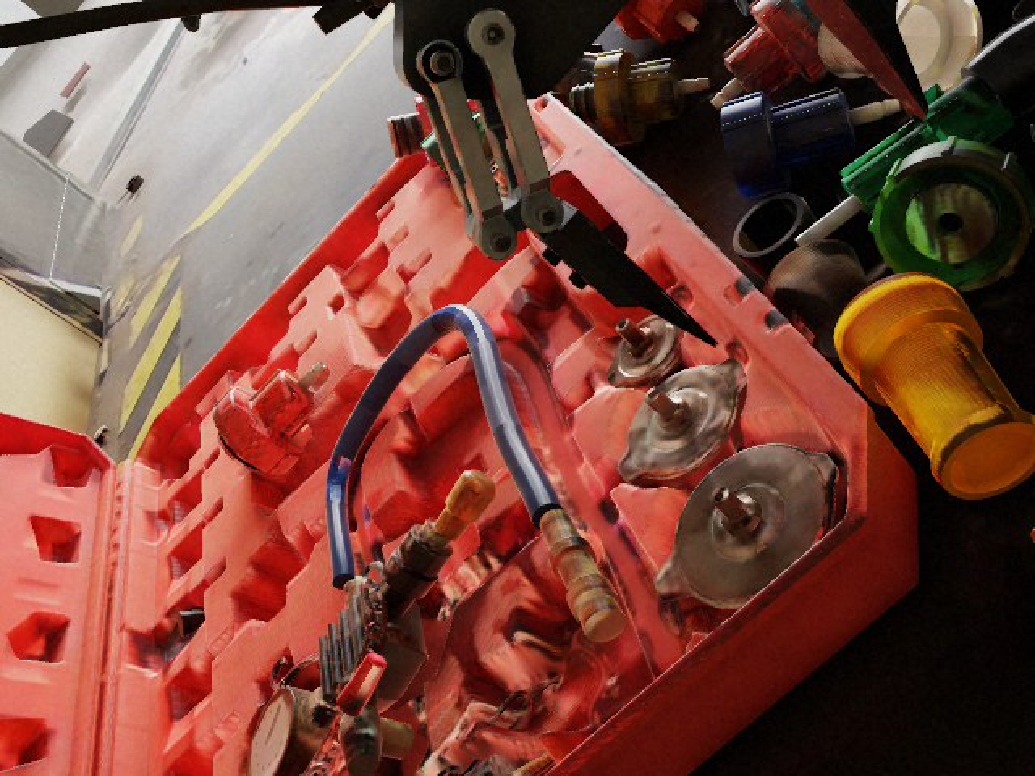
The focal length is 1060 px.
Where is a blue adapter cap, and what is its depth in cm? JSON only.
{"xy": [811, 131], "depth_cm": 53.0}
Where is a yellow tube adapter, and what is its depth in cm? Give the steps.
Pixel: (904, 348)
Opposite edges: (871, 284), (1007, 489)
Size in pixels = sqrt((1007 - 871)^2 + (489 - 284)^2) = 246 px
Actual size ≈ 9.0 cm
Depth = focal length * actual size / size in pixels = 1060 * 9.0 / 246 = 38.8 cm
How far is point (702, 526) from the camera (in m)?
0.416
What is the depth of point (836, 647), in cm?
38.9
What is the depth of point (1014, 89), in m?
0.452
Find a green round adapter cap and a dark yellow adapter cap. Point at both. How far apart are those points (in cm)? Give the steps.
Green round adapter cap: pixel (971, 185), depth ≈ 41.4 cm
Dark yellow adapter cap: pixel (659, 91), depth ≈ 65.9 cm
Offset in the image plane ≈ 13.7 cm
Depth offset = 65.9 - 41.4 = 24.5 cm
Total distance = sqrt(offset in the image plane^2 + depth offset^2) = sqrt(13.7^2 + 24.5^2) = 28.1 cm
